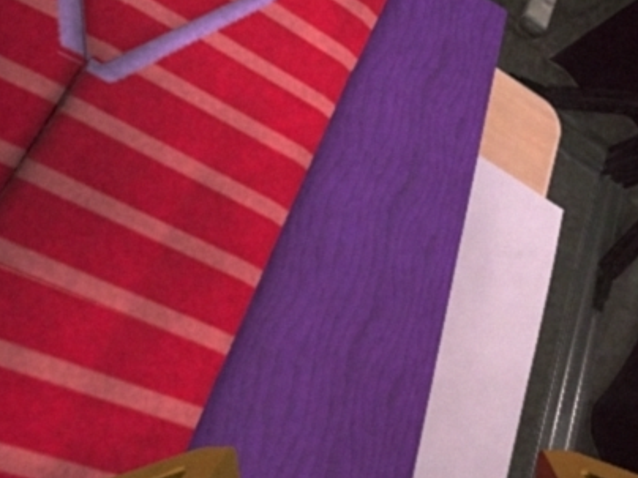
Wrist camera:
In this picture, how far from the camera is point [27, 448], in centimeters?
18.3 cm from the camera.
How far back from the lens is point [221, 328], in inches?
That's 8.3 in.
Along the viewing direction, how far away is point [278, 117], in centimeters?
Maybe 23.6 cm.
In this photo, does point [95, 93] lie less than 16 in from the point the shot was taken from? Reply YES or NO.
YES.
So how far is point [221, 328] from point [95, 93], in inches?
That's roughly 3.6 in.
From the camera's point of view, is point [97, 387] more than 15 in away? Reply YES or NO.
NO.
